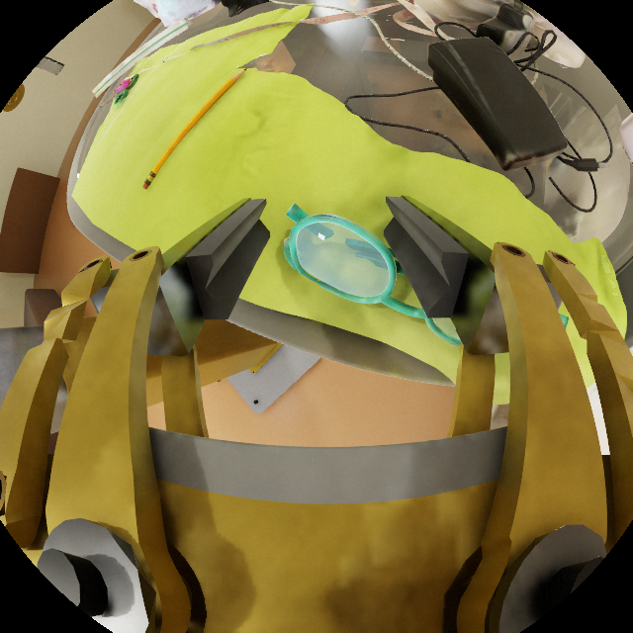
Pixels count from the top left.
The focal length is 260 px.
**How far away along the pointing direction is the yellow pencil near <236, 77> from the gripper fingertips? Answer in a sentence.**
The yellow pencil near <236, 77> lies ahead of the gripper tips, along the gripper axis, by 117 mm.

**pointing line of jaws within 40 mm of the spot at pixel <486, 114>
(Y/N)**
N

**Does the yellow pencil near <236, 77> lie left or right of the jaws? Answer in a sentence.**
To grasp the yellow pencil near <236, 77>, the jaws have to slide left.

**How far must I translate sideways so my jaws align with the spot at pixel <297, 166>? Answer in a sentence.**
Relative to the jaws, the side-to-side position of the spot at pixel <297, 166> is 17 mm to the left.

